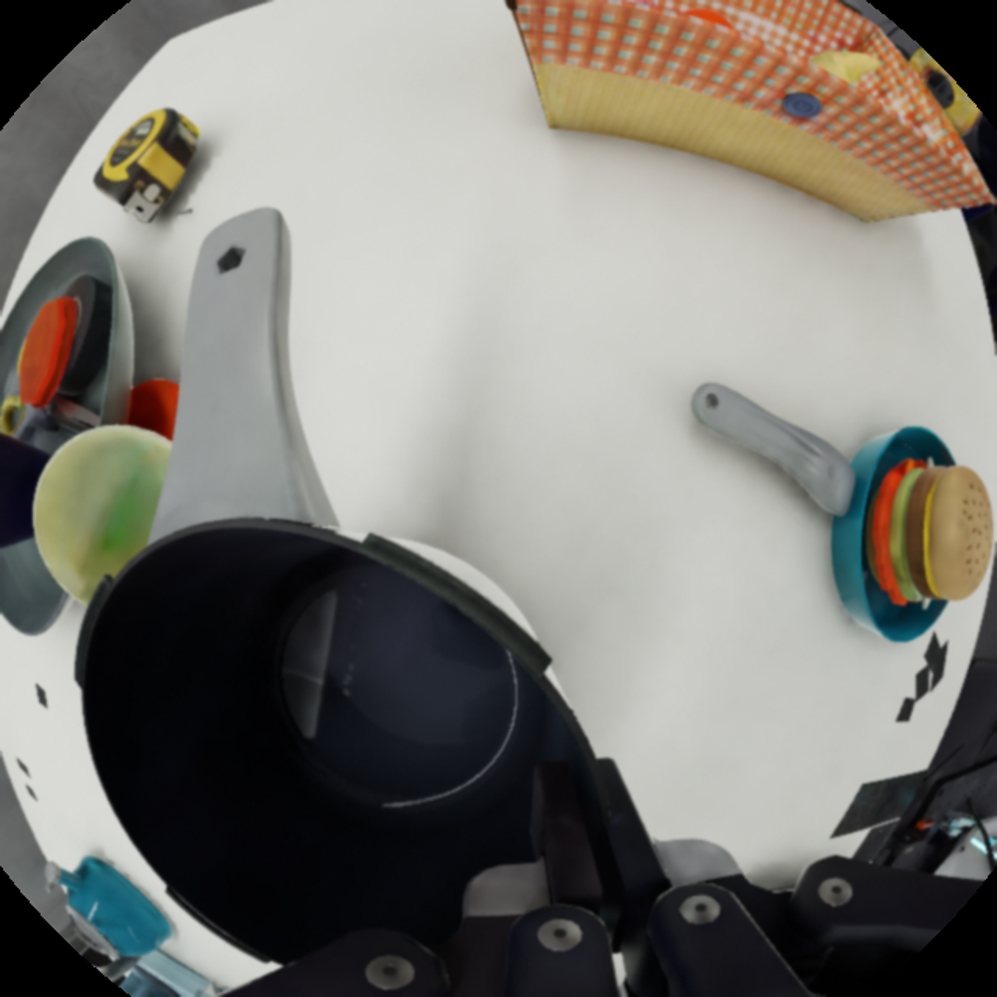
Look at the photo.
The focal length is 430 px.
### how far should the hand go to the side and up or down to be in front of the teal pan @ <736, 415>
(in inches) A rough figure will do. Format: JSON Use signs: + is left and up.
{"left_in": -3, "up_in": 4}

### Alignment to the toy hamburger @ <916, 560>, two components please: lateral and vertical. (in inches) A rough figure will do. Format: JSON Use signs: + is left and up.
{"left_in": -7, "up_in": 1}

